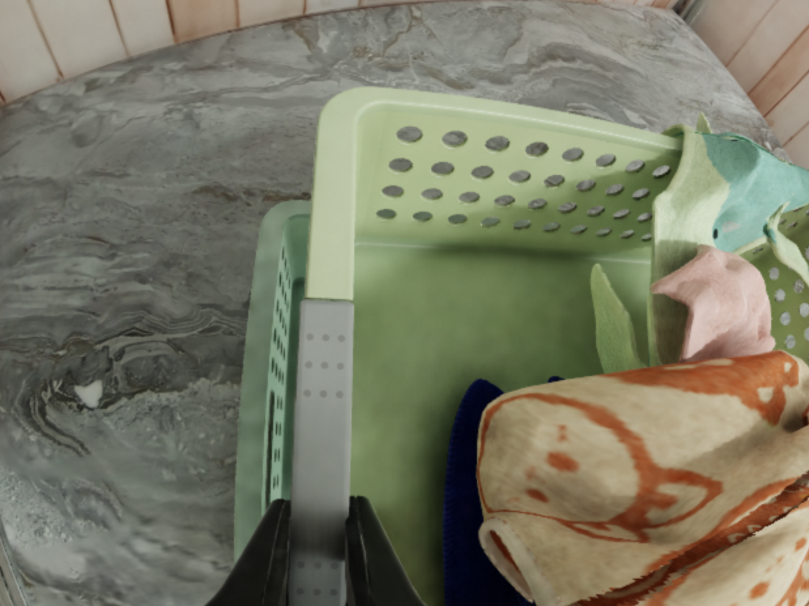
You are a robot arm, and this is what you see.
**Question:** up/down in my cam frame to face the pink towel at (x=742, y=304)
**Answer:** up

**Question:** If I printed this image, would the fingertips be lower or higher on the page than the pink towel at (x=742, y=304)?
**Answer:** lower

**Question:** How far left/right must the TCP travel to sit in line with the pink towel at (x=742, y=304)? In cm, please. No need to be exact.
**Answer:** right: 12

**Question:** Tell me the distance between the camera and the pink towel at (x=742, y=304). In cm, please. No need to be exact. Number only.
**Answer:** 9

